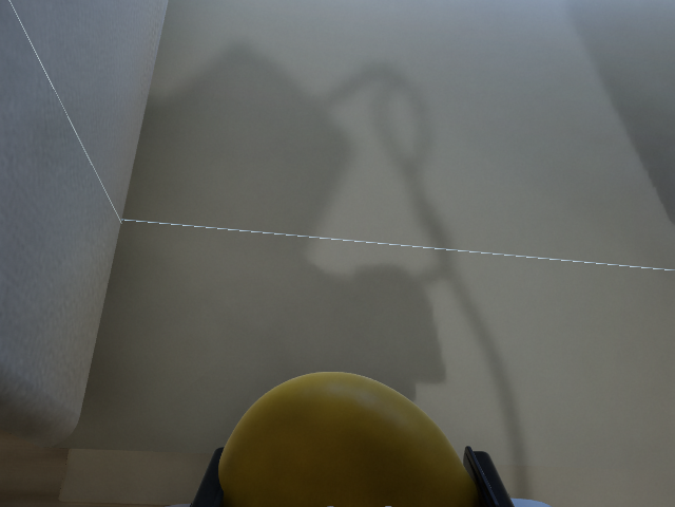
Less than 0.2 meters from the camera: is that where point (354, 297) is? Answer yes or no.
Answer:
No
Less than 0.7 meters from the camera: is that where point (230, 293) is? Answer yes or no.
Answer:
Yes
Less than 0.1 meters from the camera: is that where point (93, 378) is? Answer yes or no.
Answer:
No
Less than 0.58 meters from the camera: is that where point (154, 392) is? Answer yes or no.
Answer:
Yes
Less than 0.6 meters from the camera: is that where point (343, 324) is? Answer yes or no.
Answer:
Yes
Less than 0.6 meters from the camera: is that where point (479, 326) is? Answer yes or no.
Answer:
Yes
